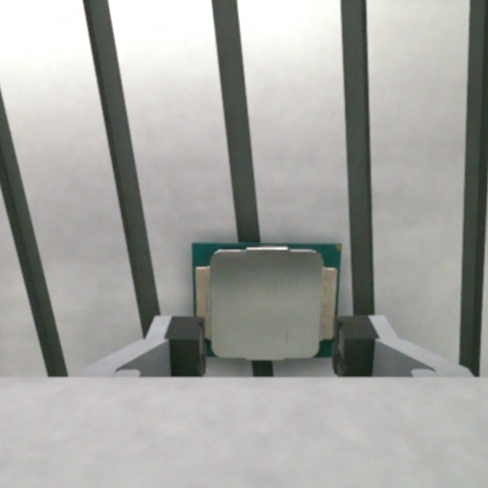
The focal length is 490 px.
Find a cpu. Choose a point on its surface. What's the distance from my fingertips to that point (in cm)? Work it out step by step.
Where the fingertips would meet: pixel (269, 335), depth ≈ 15.1 cm
Cpu: pixel (299, 303), depth ≈ 17.7 cm
Forward = object depth - fingertip depth = 17.7 - 15.1 = 2.6 cm
Right of the fingertips ≈ 1.2 cm
Down from the fingertips ≈ -0.7 cm
Distance = √(forward² + right² + down²) = √(2.6² + 1.2² + (-0.7)²) = 2.9 cm
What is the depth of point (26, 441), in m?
0.079
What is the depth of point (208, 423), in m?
0.083
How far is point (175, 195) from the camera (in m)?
0.172
